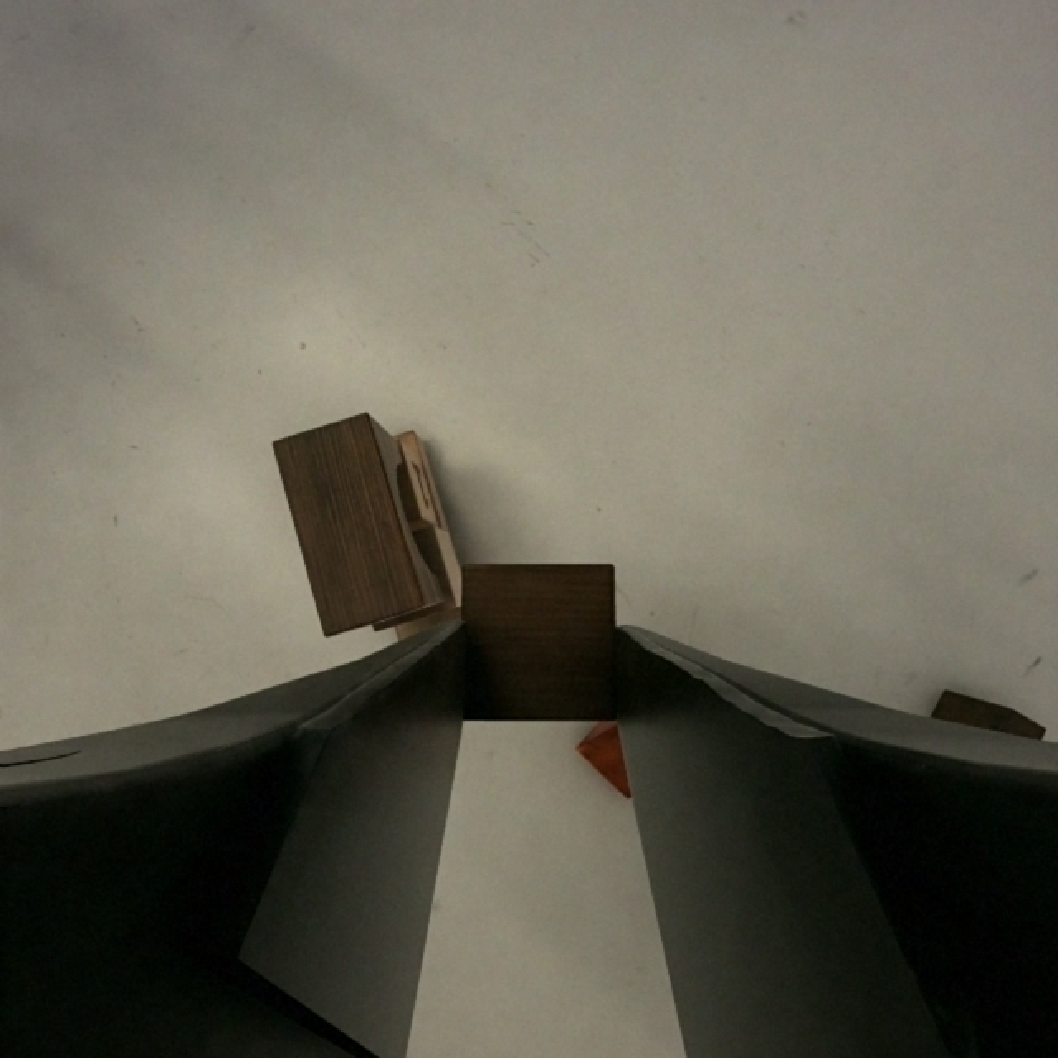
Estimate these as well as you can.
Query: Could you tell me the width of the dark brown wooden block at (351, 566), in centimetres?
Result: 3.1 cm.
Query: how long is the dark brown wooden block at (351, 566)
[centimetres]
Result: 5.9 cm.
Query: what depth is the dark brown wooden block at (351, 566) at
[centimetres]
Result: 14.2 cm.
